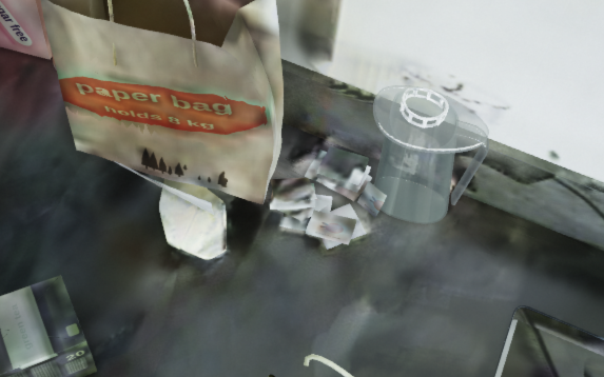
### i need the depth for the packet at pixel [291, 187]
Roughly 100.8 centimeters.

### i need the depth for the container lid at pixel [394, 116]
Roughly 87.6 centimeters.

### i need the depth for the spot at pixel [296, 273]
Roughly 95.0 centimeters.

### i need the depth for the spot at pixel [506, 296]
Roughly 95.7 centimeters.

